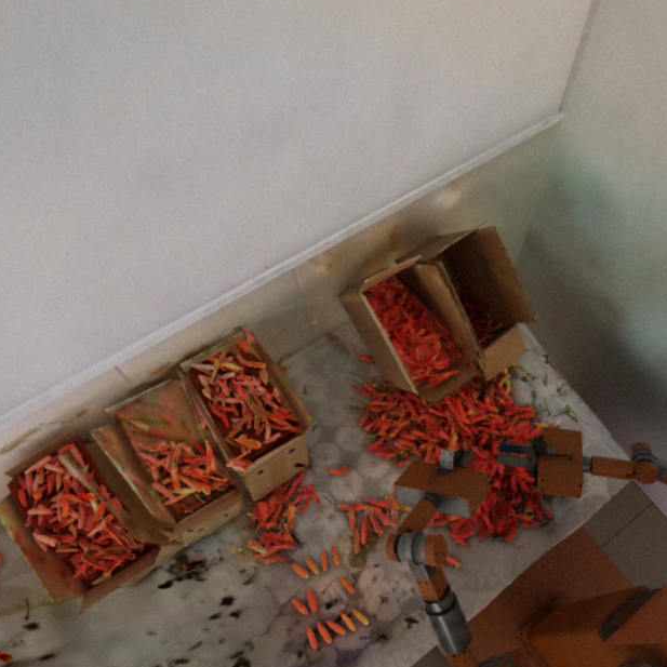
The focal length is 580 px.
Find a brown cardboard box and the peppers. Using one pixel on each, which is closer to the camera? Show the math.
Brown cardboard box: pixel (498, 284), depth ≈ 139.2 cm
Peppers: pixel (249, 431), depth ≈ 117.0 cm
Comparison: 117.0 < 139.2
Closer to the camera: peppers
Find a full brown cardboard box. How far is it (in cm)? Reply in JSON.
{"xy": [137, 477], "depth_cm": 111.6}
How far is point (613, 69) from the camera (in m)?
1.256
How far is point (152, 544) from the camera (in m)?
1.115
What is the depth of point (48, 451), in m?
1.118
